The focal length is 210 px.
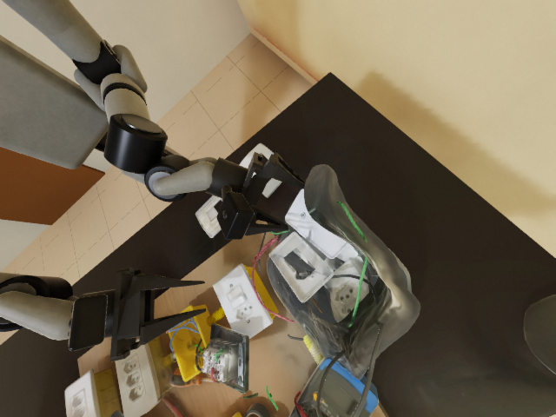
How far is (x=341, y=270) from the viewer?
12.72 inches

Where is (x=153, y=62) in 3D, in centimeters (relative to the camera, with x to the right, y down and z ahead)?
(-94.0, -110.3, 157.2)

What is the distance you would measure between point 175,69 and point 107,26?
1.454 ft

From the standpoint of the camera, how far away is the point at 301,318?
0.33 meters

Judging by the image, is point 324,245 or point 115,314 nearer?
point 115,314

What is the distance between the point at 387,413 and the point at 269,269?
0.27 meters

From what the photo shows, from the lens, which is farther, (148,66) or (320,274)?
(148,66)

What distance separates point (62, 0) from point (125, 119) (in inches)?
10.15

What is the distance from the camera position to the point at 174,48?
157.5cm

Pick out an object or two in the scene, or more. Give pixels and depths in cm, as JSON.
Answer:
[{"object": "white switch plate", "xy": [243, 321], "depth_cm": 34.6}]

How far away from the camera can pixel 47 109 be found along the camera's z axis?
0.39 meters

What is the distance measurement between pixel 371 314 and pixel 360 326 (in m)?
0.02

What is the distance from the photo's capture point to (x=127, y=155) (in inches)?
10.21

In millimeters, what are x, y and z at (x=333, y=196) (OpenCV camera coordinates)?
(63, -13, 240)

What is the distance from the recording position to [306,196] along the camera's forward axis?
0.875ft

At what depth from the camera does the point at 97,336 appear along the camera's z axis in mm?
184

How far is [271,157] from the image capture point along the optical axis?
29.1 centimetres

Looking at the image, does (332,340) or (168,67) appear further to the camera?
(168,67)
